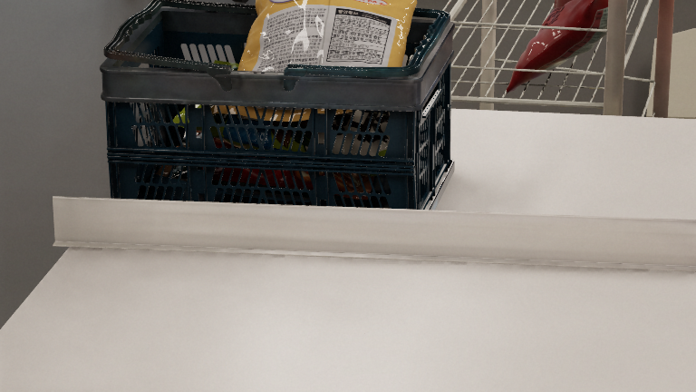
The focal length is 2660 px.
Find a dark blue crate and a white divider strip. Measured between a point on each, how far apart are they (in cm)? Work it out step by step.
Dark blue crate: at (420, 152), depth ≈ 247.6 cm
White divider strip: at (226, 231), depth ≈ 243.2 cm
Offset across the image ≈ 19.4 cm
Depth offset = 247.6 − 243.2 = 4.4 cm
Distance = √(offset across the image² + depth offset²) = √(19.4² + 4.4²) = 19.9 cm
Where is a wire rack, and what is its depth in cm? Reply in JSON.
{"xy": [662, 59], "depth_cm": 374.1}
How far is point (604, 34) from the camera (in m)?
3.145
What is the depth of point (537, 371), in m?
2.164
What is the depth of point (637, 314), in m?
2.274
